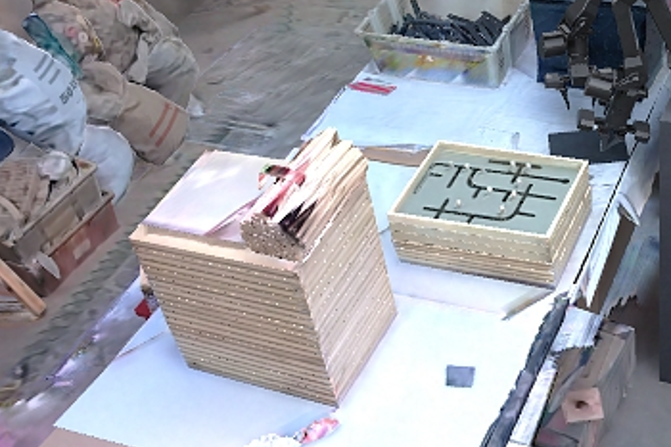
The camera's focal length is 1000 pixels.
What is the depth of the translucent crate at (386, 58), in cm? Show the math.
Physical span ≈ 54.6 cm
Edges: (356, 27), (530, 37)
Apparent span = sqrt((530 - 356)^2 + (37 - 27)^2) = 174 px
Depth = focal length * physical span / apparent span = 1000 * 54.6 / 174 = 313.8 cm
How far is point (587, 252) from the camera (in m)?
2.444
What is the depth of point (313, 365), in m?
2.058
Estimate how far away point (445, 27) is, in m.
3.167
